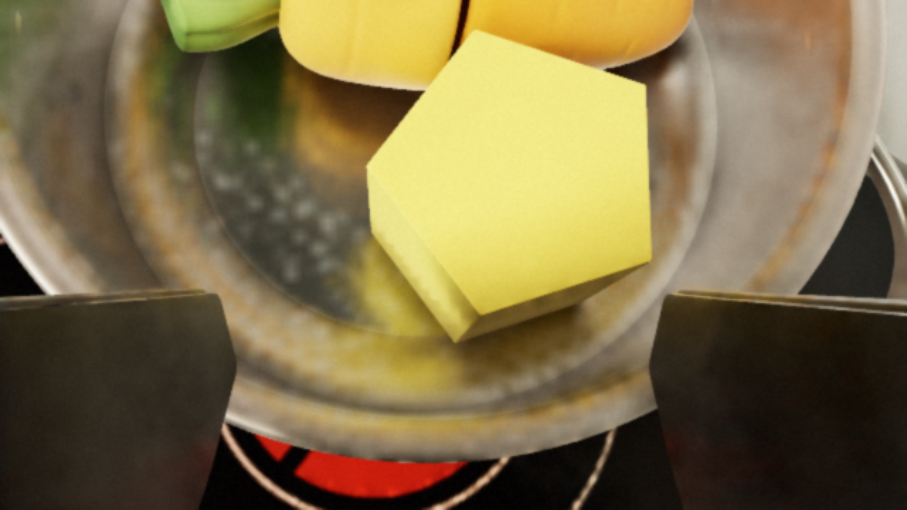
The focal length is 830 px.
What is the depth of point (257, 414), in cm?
9.4
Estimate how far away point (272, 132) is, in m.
0.154
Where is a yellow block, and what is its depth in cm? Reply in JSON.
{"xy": [481, 213], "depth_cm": 11.1}
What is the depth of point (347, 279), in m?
0.150
